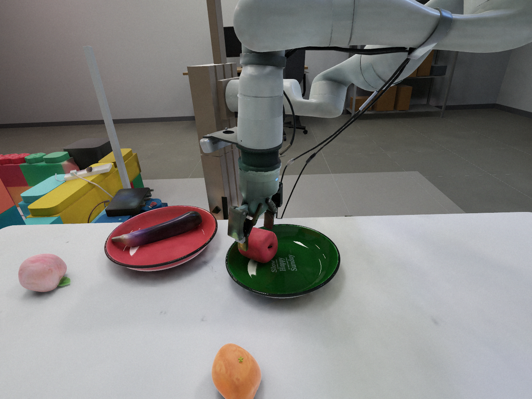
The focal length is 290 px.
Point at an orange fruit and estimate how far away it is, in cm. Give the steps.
Pixel: (236, 380)
Endpoints: (211, 371), (260, 371)
Size in the image = 260 - 211 = 49 px
Physical size ≈ 6.3 cm
Depth = focal length * physical size / size in the image = 290 * 6.3 / 49 = 37.3 cm
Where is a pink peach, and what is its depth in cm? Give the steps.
Pixel: (40, 266)
Endpoints: (37, 254), (47, 291)
Size in the image = sqrt((47 - 37)^2 + (291 - 254)^2) = 38 px
Physical size ≈ 7.3 cm
Depth = focal length * physical size / size in the image = 290 * 7.3 / 38 = 55.7 cm
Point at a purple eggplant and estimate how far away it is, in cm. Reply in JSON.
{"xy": [139, 236], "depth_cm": 65.5}
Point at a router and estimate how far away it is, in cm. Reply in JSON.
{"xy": [136, 197], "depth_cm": 132.3}
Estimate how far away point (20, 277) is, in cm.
53.3
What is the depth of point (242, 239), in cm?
52.4
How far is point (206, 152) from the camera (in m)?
0.513
